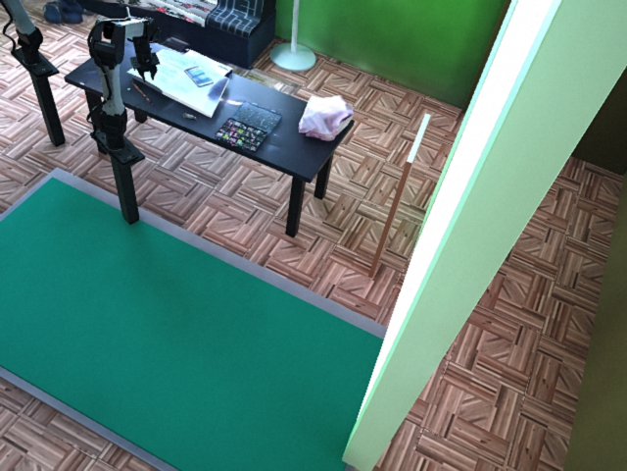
Quick one: depth of the bead organizer box located at (245, 120), in m? Tell me briefly.
Answer:
Close to 2.38 meters.
Which sits further from the lens, the crumpled bag located at (327, 122) or the standing fan located at (284, 53)? Tell me briefly.
Answer:
The standing fan lies farther out.
camera to the surface at (3, 467) distance pls
Give it in m. Tell me briefly.
Answer:
It's 1.88 meters away.
Guess how far the surface at (216, 185) is from the lens. Give it in m. Tell me briefly.
Answer:
About 2.73 meters from the camera.
